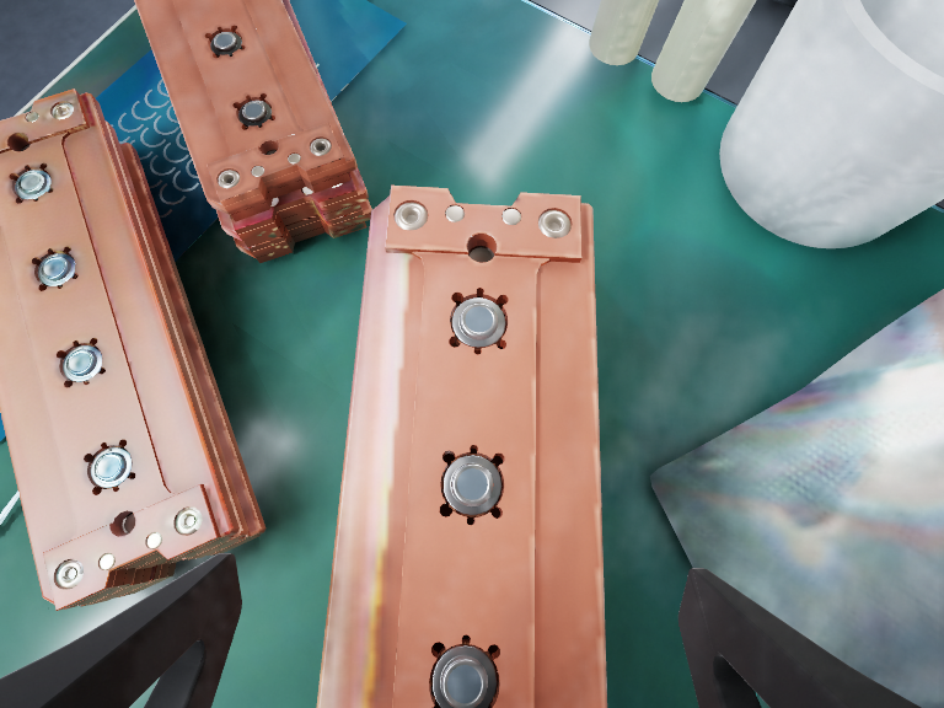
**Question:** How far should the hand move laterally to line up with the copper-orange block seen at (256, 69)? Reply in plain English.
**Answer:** The arm's lateral step to align the jaws with the copper-orange block seen at (256, 69) is 90 millimeters to the left.

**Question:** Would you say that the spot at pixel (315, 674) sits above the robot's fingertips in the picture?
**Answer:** No.

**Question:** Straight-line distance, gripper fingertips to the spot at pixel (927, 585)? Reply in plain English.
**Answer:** Distance from the fingertips to the spot at pixel (927, 585): 183 millimeters.

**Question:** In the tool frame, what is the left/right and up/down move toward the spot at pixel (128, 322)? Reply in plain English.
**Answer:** Before approaching the spot at pixel (128, 322), the arm must first move 123 millimeters to the left and 18 millimeters up.

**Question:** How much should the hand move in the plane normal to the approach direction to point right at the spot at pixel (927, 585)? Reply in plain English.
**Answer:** The in-plane displacement from the gripper axis to the spot at pixel (927, 585) amounts to 159 millimeters to the right and 63 millimeters down.

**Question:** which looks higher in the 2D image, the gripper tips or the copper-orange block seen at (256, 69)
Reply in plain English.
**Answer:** The copper-orange block seen at (256, 69) is higher in the 2D image.

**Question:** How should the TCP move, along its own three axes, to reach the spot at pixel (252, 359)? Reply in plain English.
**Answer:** In the end effector's own frame, reaching the spot at pixel (252, 359) takes a move of 96 millimeters to the left, 11 millimeters down and 141 millimeters forward.

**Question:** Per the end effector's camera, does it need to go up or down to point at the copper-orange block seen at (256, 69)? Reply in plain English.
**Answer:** In the camera picture, the jaws need to travel toward the copper-orange block seen at (256, 69) by going up.

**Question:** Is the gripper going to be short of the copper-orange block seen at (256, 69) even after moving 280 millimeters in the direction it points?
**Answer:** No

